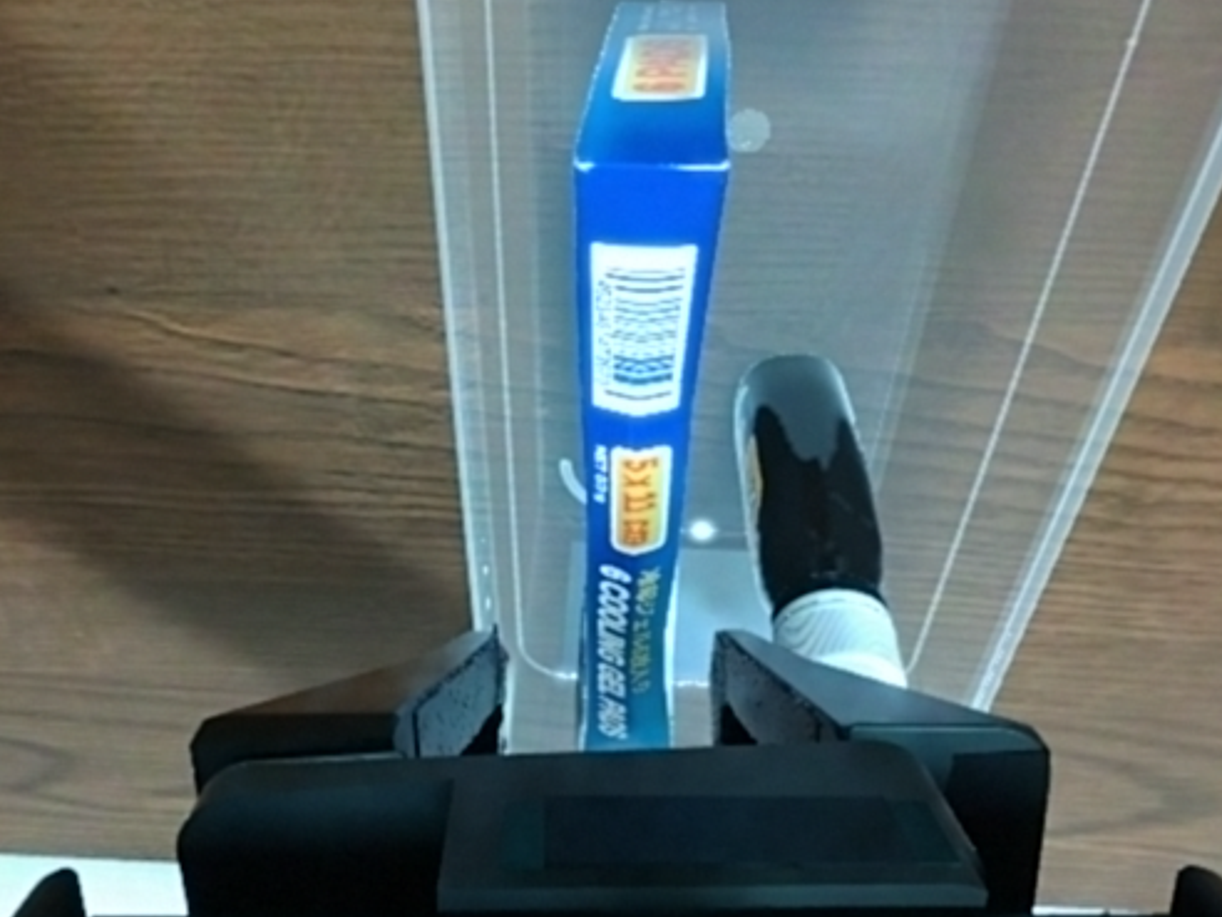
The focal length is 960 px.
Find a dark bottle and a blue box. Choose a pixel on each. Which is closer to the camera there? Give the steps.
Dark bottle: at (798, 505), depth ≈ 24.6 cm
Blue box: at (632, 356), depth ≈ 17.7 cm
Compare the depths: 17.7 < 24.6
Answer: blue box
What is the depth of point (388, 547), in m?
0.365
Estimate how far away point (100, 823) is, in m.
0.502
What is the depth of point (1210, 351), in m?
0.294
